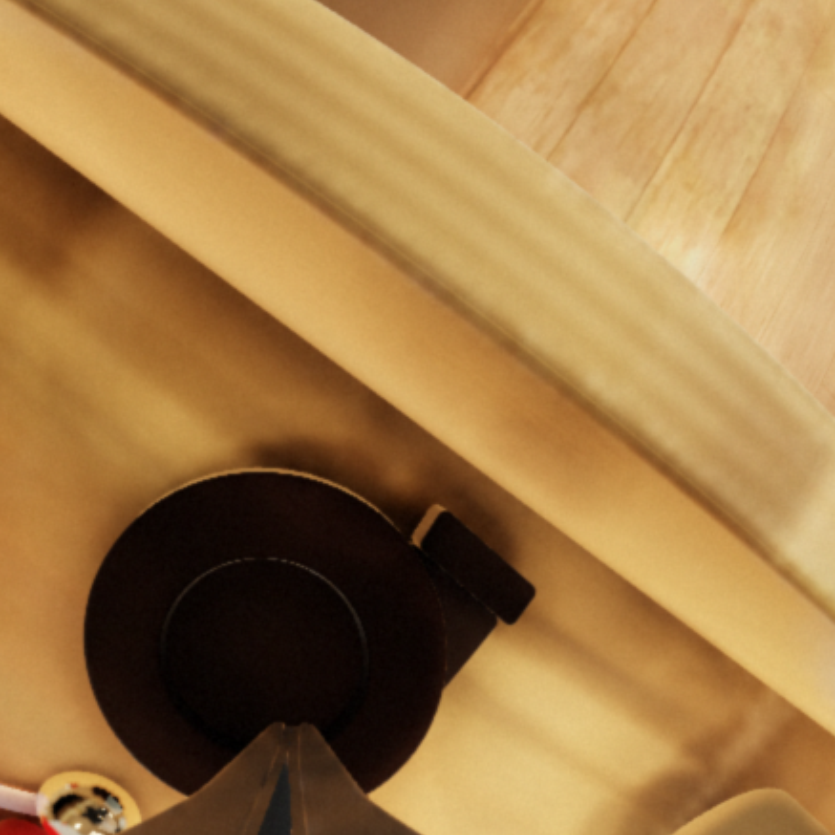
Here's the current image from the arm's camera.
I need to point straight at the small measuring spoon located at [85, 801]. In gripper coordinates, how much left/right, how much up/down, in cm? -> left: 4.0 centimetres / down: 3.8 centimetres
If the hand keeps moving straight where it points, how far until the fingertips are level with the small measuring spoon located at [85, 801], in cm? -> 1.0 centimetres
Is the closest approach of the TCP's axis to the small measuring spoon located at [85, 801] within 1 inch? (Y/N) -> N
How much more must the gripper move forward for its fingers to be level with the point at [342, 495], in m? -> 0.034 metres
